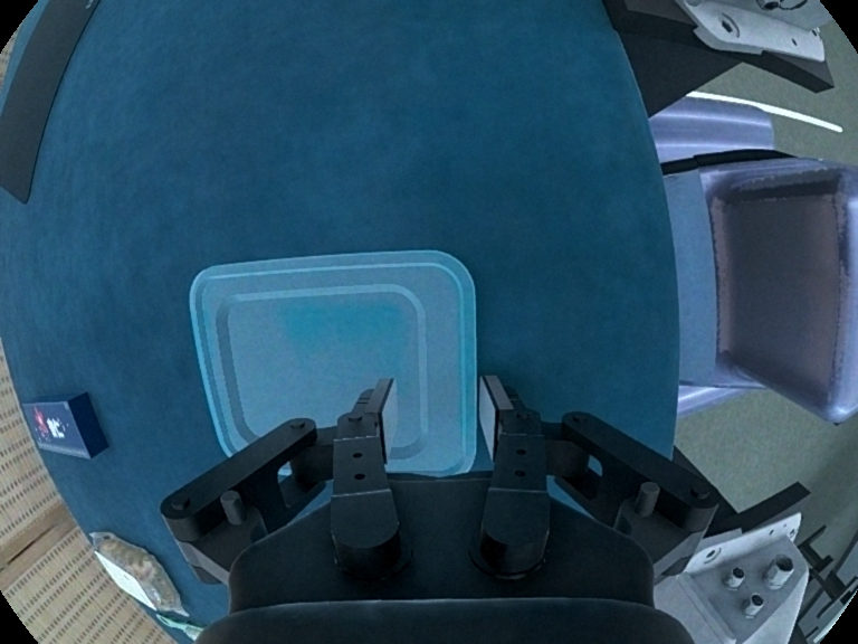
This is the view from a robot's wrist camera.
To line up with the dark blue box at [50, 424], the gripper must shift left.
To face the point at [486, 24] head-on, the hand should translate 0.9 inches to the right and 7.1 inches up.
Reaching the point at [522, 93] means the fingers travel 1.5 inches to the right, 5.5 inches up and 0.5 inches forward.
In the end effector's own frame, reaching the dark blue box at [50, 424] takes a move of 14.3 inches to the left, 2.6 inches down and 0.4 inches forward.
